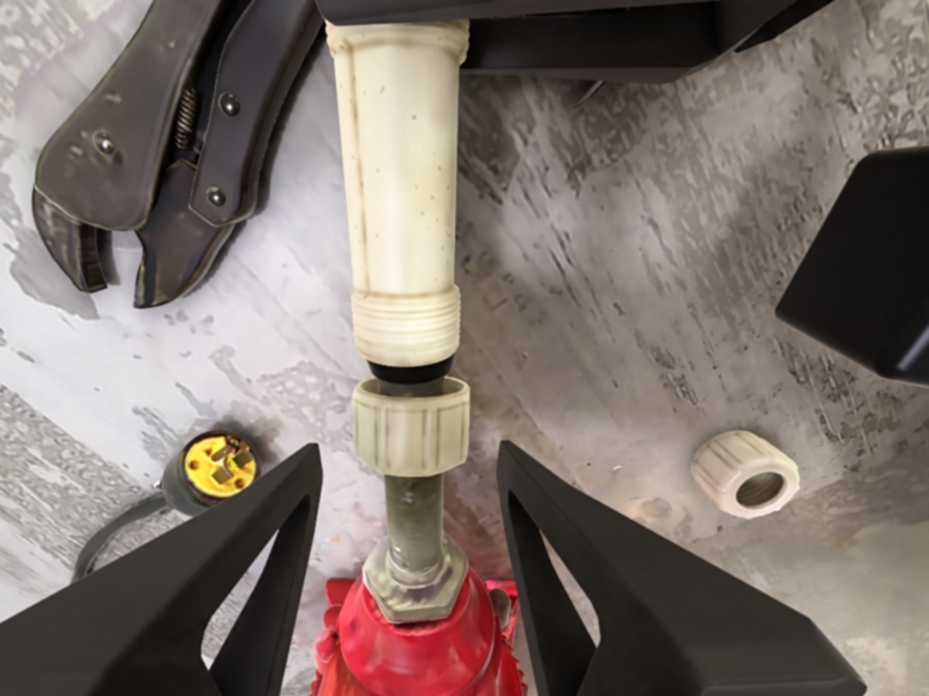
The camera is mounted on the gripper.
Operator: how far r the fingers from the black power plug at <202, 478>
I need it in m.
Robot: 0.115
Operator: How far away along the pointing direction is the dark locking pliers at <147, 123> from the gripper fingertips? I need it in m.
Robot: 0.070
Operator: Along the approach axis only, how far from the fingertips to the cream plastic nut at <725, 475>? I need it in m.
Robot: 0.041
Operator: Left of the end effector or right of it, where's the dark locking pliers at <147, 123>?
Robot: left
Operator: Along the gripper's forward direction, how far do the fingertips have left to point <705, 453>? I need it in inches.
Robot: 2.2
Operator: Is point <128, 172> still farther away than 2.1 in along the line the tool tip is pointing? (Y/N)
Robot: Y
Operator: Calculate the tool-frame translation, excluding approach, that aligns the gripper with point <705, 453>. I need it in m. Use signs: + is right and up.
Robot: (0.151, -0.054)
